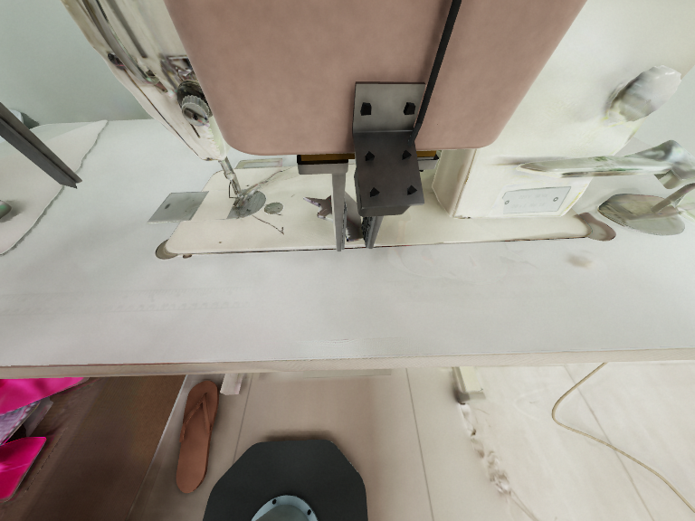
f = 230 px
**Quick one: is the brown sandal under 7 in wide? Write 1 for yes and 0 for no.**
1

